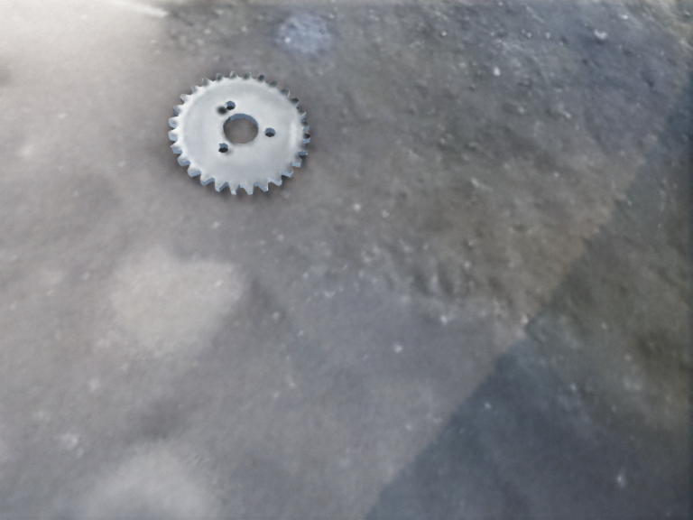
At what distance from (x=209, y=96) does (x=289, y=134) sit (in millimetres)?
40

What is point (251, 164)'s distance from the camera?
7.90 inches

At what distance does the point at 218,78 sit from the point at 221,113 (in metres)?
0.02

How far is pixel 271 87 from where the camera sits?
215 millimetres

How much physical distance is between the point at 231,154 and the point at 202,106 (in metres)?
0.03

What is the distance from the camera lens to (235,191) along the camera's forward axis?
0.647ft

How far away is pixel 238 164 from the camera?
0.20 meters

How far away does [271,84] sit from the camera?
0.21 metres

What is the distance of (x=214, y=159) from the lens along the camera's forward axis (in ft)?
0.65

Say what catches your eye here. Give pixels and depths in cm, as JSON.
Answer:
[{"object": "grey sprocket", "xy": [268, 160], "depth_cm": 20.3}]

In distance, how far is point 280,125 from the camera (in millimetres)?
209

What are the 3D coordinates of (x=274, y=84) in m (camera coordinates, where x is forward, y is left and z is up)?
(0.216, 0.034, 0.084)

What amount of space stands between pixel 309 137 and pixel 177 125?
0.06 m

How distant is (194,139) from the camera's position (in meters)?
0.20

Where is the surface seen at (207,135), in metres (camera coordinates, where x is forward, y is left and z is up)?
(0.202, 0.062, 0.055)
